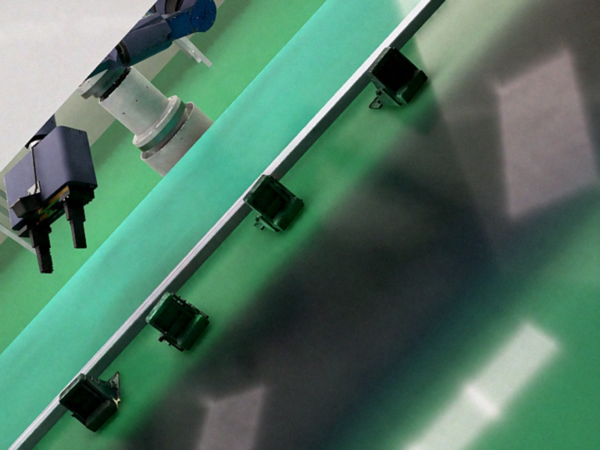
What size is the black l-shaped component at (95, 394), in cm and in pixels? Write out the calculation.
Physical span: about 7.8 cm
Edges: (73, 417), (119, 371)
Apparent span = sqrt((119 - 73)^2 + (417 - 371)^2) = 65 px
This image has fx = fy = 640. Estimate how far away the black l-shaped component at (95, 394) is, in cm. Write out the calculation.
Depth = focal length * physical span / apparent span = 640 * 7.8 / 65 = 76.8 cm
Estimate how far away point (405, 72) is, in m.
0.760
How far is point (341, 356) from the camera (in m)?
0.547
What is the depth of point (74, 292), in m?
1.170
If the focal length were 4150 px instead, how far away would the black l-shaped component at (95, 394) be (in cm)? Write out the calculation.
Depth = focal length * physical span / apparent span = 4150 * 7.8 / 65 = 498.0 cm
